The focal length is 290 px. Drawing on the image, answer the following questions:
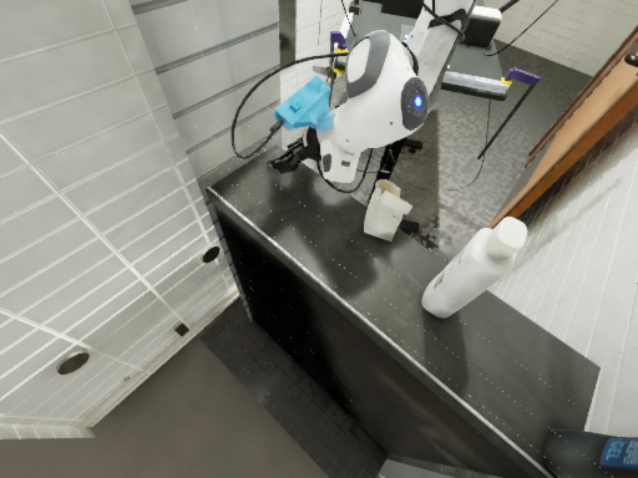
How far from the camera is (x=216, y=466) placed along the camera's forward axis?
1175 mm

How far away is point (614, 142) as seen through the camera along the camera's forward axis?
119.8 cm

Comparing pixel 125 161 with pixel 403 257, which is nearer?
pixel 403 257

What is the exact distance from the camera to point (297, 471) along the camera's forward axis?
1187 millimetres

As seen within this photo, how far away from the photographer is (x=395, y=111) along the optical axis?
1.357ft

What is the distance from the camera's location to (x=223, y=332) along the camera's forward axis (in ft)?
4.48

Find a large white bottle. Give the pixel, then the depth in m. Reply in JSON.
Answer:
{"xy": [469, 279], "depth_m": 0.412}

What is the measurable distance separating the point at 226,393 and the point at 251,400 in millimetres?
116

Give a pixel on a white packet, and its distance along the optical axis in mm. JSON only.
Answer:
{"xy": [384, 228], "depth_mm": 583}

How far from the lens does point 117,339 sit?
0.96 metres

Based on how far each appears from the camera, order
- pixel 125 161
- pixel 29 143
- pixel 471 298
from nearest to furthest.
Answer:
pixel 471 298 → pixel 29 143 → pixel 125 161

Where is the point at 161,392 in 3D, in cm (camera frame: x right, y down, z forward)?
(-69.6, 67.9, 129.9)

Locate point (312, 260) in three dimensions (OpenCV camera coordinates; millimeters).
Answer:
(-13, 42, 571)

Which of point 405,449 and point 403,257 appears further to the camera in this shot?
point 405,449

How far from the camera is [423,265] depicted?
58.5 centimetres

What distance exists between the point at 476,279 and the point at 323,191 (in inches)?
14.89

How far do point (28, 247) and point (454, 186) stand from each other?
2.12 metres

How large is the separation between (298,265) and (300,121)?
259mm

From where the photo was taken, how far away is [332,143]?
506mm
